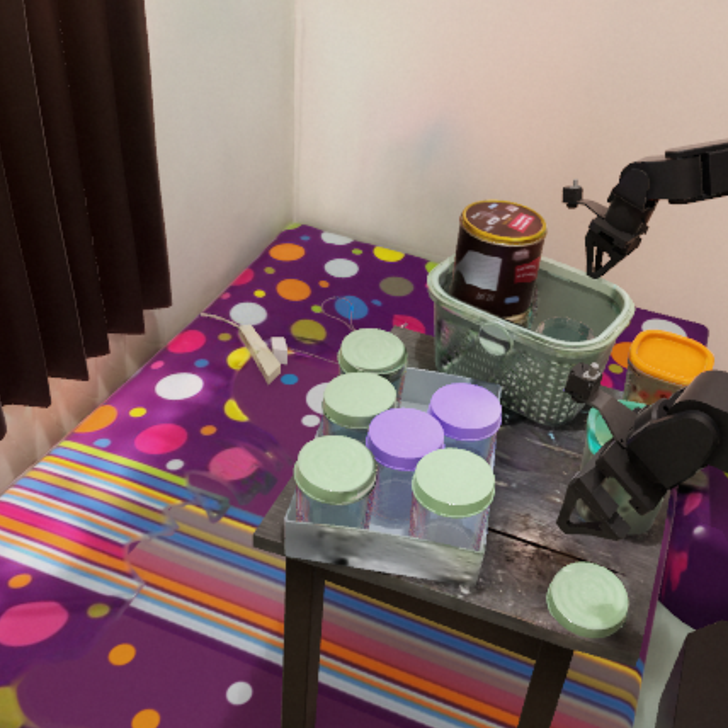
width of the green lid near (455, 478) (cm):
9.6
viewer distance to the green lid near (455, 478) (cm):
99.2
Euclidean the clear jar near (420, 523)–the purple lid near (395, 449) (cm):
9.2
